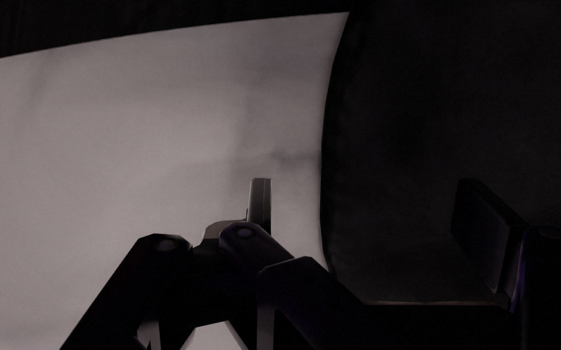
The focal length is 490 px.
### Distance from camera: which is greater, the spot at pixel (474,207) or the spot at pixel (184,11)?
spot at pixel (184,11)

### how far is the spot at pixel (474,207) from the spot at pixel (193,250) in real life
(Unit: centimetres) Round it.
9

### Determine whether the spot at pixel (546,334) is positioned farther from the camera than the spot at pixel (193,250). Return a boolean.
false

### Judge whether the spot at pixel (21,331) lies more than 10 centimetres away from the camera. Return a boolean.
true

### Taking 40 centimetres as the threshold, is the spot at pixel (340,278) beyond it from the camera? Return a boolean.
false

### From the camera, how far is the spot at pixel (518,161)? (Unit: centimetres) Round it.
20

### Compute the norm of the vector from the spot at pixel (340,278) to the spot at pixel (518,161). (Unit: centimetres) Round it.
9

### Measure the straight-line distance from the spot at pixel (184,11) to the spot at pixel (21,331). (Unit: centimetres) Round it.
80

